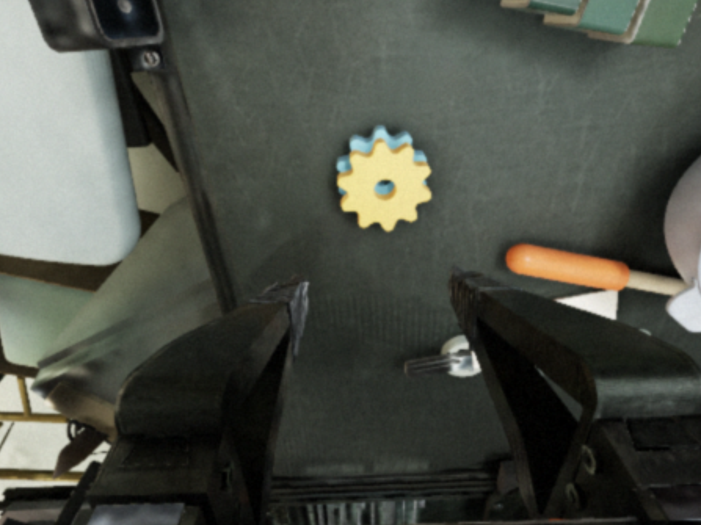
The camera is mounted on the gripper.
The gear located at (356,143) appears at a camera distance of 22.2 cm.
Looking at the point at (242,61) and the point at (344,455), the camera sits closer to the point at (242,61).
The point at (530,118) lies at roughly 22.6 cm from the camera.
